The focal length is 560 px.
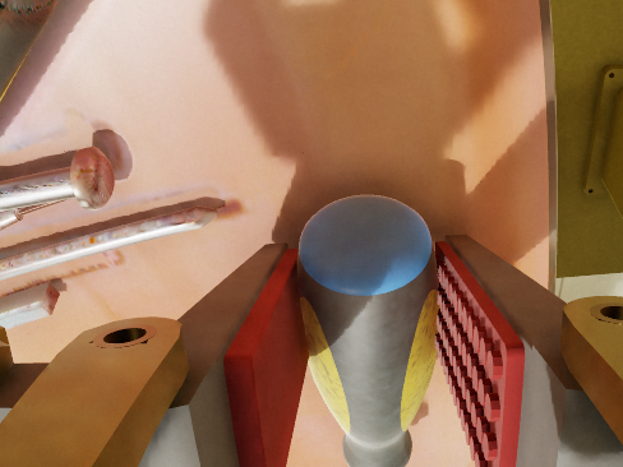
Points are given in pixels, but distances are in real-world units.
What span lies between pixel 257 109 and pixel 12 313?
78mm

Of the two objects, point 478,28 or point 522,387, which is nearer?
point 522,387

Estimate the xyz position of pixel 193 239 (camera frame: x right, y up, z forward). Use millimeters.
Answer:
(-24, -1, 115)

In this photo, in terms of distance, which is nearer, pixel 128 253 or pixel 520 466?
pixel 520 466

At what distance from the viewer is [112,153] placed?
0.329 ft

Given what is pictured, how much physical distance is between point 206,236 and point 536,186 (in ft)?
0.218

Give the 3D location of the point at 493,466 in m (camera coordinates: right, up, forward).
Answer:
(0.021, -0.026, 0.058)

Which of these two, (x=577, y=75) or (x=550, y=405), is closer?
(x=550, y=405)

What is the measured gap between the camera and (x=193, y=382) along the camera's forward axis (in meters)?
0.048

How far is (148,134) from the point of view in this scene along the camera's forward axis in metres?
0.098

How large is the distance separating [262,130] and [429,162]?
3.0 cm

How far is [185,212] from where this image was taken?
105 millimetres

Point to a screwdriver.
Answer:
(372, 356)

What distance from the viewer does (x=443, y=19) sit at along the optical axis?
8.2 centimetres

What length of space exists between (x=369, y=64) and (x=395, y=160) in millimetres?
20

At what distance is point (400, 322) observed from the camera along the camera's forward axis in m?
0.089

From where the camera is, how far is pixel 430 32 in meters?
0.083

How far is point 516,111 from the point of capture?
0.092 meters
